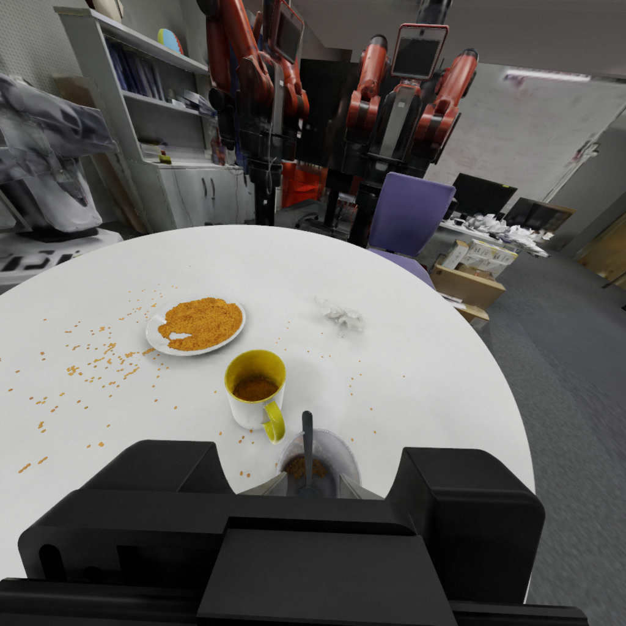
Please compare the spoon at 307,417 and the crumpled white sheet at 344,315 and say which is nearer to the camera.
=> The spoon
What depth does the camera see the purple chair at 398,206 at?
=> 133.5 cm
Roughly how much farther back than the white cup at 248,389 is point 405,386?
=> 9.1 cm
